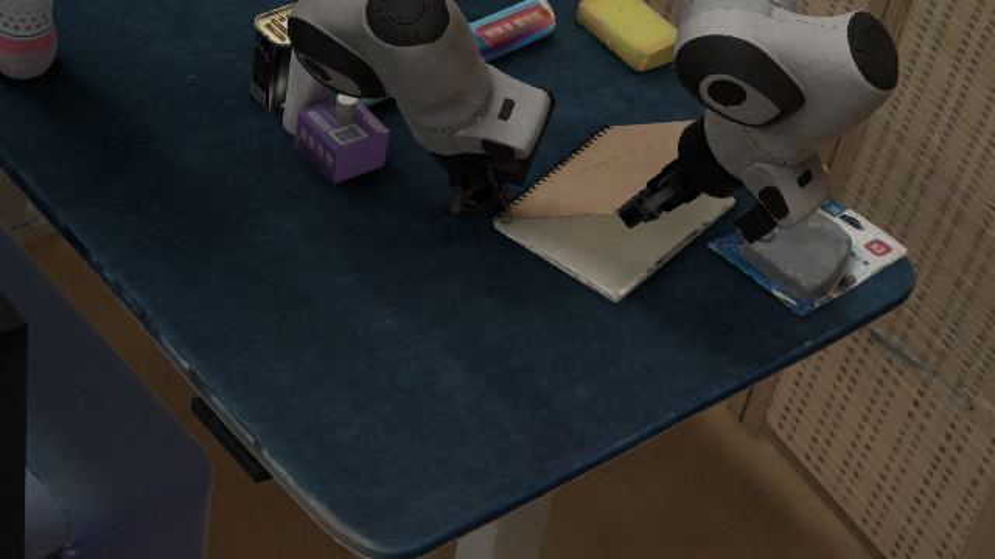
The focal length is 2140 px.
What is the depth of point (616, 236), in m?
2.106
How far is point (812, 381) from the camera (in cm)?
285.3
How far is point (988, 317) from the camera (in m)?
2.542
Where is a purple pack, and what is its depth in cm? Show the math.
Location: (313, 137)
Edges: (300, 152), (383, 125)
Span in the image = sqrt((383 - 300)^2 + (152 - 125)^2) = 87 px
True span ≈ 8.9 cm
Distance = focal length * true span / span in the image = 2140 * 8.9 / 87 = 218.9 cm
